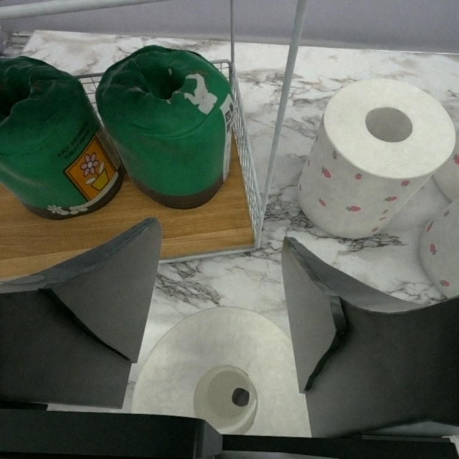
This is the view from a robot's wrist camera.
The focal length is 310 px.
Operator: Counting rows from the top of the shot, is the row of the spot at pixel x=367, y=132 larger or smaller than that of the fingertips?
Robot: The row number is smaller for the spot at pixel x=367, y=132.
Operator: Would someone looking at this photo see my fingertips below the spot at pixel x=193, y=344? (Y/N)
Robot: N.
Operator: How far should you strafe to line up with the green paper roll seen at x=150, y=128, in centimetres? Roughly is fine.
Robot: That's 6 centimetres to the left.
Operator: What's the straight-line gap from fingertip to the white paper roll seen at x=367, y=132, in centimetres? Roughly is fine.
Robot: I estimate 18 centimetres.
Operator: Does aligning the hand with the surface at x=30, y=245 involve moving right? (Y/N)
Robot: N.
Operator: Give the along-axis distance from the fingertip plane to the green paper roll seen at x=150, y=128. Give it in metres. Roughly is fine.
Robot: Still 0.12 metres.
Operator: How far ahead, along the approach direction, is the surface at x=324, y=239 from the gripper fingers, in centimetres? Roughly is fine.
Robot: Approx. 11 centimetres.
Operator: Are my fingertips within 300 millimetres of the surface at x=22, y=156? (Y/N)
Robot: Y.
